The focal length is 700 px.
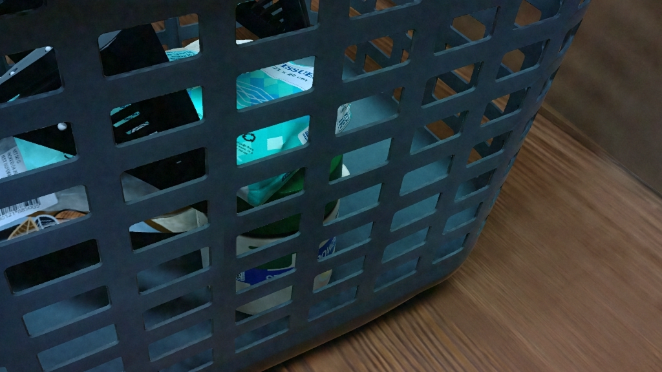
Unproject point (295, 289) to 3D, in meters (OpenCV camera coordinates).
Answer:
(-0.015, 0.043, 0.290)

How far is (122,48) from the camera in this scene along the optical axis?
0.668ft

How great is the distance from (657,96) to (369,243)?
10.19 inches

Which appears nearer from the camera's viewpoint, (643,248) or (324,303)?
(324,303)

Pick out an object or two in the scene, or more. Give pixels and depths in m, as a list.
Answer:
- grey plastic basket (75,283): 0.217 m

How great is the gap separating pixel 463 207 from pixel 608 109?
0.219m

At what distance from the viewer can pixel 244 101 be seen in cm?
28.6

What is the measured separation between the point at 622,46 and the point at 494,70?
9.52 inches

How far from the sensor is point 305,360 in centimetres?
35.9

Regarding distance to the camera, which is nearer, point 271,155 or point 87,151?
point 87,151

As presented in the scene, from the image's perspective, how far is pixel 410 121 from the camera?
253 mm

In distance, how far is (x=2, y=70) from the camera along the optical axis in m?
0.415

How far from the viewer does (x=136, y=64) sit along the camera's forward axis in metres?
0.209

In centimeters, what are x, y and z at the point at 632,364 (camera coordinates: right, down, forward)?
(15.8, 9.4, 36.9)

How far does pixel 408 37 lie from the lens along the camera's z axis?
424mm

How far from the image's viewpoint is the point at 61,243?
203 millimetres

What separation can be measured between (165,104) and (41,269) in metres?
0.178

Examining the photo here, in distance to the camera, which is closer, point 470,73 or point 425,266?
point 425,266
